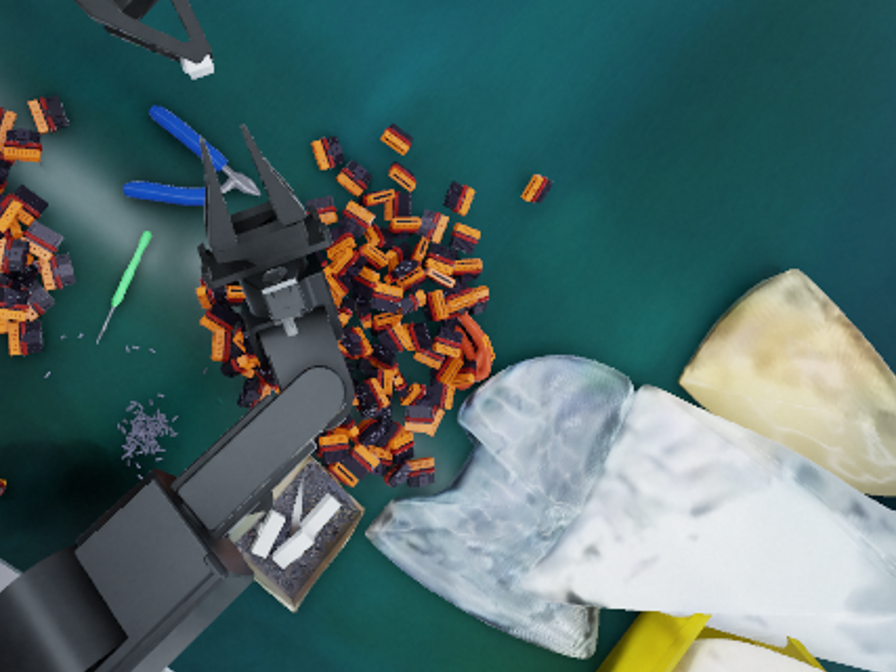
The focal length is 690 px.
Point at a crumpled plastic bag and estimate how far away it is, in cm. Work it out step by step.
Pixel: (580, 412)
Opposite edges: (476, 617), (514, 363)
Size in pixels = √((514 - 476)² + (617 - 363)²) = 257 px
Physical size ≈ 32.1 cm
Depth = focal length × physical size / size in pixels = 690 × 32.1 / 257 = 86.2 cm
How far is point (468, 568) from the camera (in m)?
0.835
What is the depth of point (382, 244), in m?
0.805
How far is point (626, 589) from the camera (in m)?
0.845
